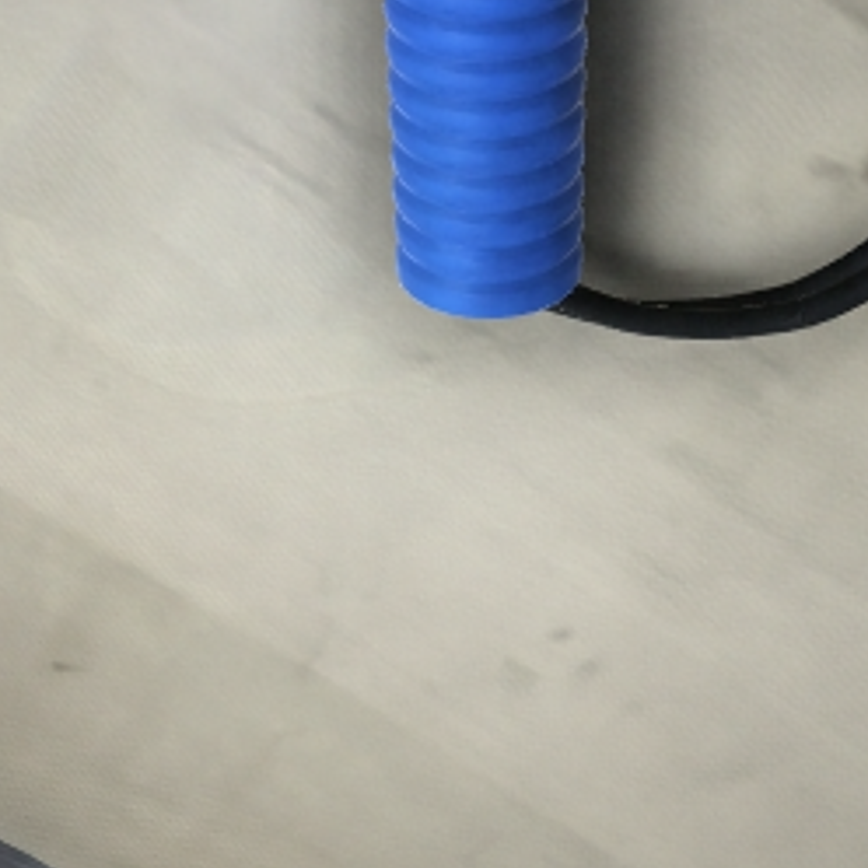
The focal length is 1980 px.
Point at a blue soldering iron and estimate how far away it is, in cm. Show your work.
Position in the image: (498, 78)
Endpoints: (388, 110), (583, 110)
Apparent size = 583 - 388 = 195 px
True size: about 1.6 cm
Depth = focal length * true size / apparent size = 1980 * 1.6 / 195 = 16.2 cm
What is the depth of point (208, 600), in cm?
20.9
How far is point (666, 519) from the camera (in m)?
0.20
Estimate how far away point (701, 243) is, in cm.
18.5
